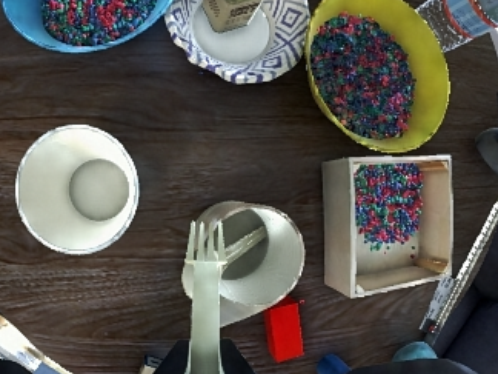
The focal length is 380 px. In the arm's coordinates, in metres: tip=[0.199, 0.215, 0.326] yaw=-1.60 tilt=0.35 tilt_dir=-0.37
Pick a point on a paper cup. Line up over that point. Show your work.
Paper cup: at (94, 171)
Where the gripper would land: (173, 246)
Offset right in the picture ≈ -0.076 m
Offset up in the picture ≈ 0.072 m
Picture right, in the arm's axes = (cos(yaw), sin(yaw)) = (cos(-1.60), sin(-1.60)) = (-0.029, -1.000)
Picture up, in the arm's axes = (-sin(yaw), cos(yaw)) = (1.000, -0.029)
Move = offset right × picture right + offset up × picture up = -0.076 × (-0.029, -1.000) + 0.072 × (1.000, -0.029) = (0.074, 0.074) m
New position = tip + move = (0.199, 0.215) + (0.074, 0.074) = (0.273, 0.289) m
Distance to move = √(0.074² + 0.074²) = 0.105 m
Lined up already (within 0.02 m)? 0.105 ≥ 0.02, so no
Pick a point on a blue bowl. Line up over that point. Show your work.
Blue bowl: at (99, 2)
Where the gripper would land: (173, 246)
Offset right in the picture ≈ -0.081 m
Offset up in the picture ≈ 0.245 m
Picture right, in the arm's axes = (cos(yaw), sin(yaw)) = (cos(-1.60), sin(-1.60)) = (-0.029, -1.000)
Picture up, in the arm's axes = (-sin(yaw), cos(yaw)) = (1.000, -0.029)
Move = offset right × picture right + offset up × picture up = -0.081 × (-0.029, -1.000) + 0.245 × (1.000, -0.029) = (0.247, 0.074) m
New position = tip + move = (0.199, 0.215) + (0.247, 0.074) = (0.446, 0.289) m
Distance to move = √(0.247² + 0.074²) = 0.258 m
Lined up already (within 0.02 m)? 0.258 ≥ 0.02, so no
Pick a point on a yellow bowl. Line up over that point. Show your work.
Yellow bowl: at (358, 39)
Where the gripper would land: (173, 246)
Offset right in the picture ≈ 0.200 m
Offset up in the picture ≈ 0.221 m
Picture right, in the arm's axes = (cos(yaw), sin(yaw)) = (cos(-1.60), sin(-1.60)) = (-0.029, -1.000)
Picture up, in the arm's axes = (-sin(yaw), cos(yaw)) = (1.000, -0.029)
Move = offset right × picture right + offset up × picture up = 0.200 × (-0.029, -1.000) + 0.221 × (1.000, -0.029) = (0.215, -0.206) m
New position = tip + move = (0.199, 0.215) + (0.215, -0.206) = (0.414, 0.009) m
Distance to move = √(0.215² + (-0.206)²) = 0.298 m
Lined up already (within 0.02 m)? 0.298 ≥ 0.02, so no
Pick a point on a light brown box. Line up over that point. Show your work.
Light brown box: at (375, 251)
Where the gripper would land: (173, 246)
Offset right in the picture ≈ 0.223 m
Offset up in the picture ≈ -0.015 m
Picture right, in the arm's axes = (cos(yaw), sin(yaw)) = (cos(-1.60), sin(-1.60)) = (-0.029, -1.000)
Picture up, in the arm's axes = (-sin(yaw), cos(yaw)) = (1.000, -0.029)
Move = offset right × picture right + offset up × picture up = 0.223 × (-0.029, -1.000) + (-0.015) × (1.000, -0.029) = (-0.021, -0.223) m
New position = tip + move = (0.199, 0.215) + (-0.021, -0.223) = (0.178, -0.008) m
Distance to move = √((-0.021)² + (-0.223)²) = 0.224 m
Lined up already (within 0.02 m)? 0.224 ≥ 0.02, so no
